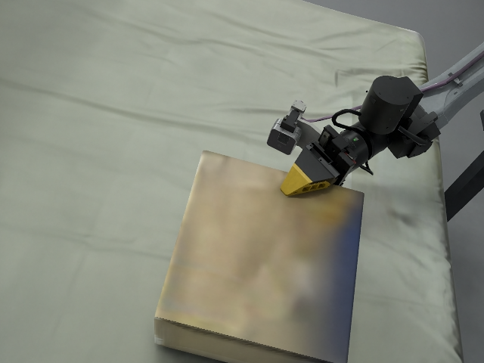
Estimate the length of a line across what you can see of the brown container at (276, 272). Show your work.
Actual size ≈ 22.4 cm
Opposite edges: (174, 245), (354, 293)
Apparent size = √((354 - 174)² + (293 - 245)²) = 186 px
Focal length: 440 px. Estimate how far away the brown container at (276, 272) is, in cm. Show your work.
Depth = focal length · actual size / apparent size = 440 · 22.4 / 186 = 53.0 cm
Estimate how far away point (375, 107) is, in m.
0.59
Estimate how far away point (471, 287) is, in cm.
129.0
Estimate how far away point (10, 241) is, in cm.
65.2
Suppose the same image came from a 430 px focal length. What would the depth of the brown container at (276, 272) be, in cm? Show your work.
Depth = focal length · actual size / apparent size = 430 · 22.4 / 186 = 51.8 cm
